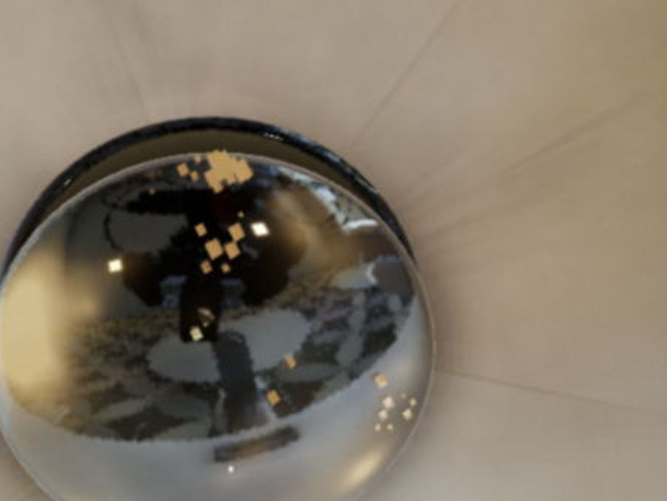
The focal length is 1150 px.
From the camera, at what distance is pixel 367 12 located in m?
0.177

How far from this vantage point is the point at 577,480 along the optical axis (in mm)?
211

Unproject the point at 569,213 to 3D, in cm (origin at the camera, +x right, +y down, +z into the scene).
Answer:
(3.8, -0.6, 19.3)

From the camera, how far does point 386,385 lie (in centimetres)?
18.0

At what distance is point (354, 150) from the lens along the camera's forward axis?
0.186 m

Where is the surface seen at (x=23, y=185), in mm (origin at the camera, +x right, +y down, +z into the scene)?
(-50, -10, 181)

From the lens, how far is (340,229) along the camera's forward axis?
17.0cm

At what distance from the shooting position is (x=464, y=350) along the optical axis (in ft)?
0.659

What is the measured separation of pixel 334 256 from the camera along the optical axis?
0.556ft

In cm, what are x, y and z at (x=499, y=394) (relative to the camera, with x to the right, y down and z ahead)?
(2.8, 2.4, 20.5)

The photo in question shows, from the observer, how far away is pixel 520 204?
19.2 cm

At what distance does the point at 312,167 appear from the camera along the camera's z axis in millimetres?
185
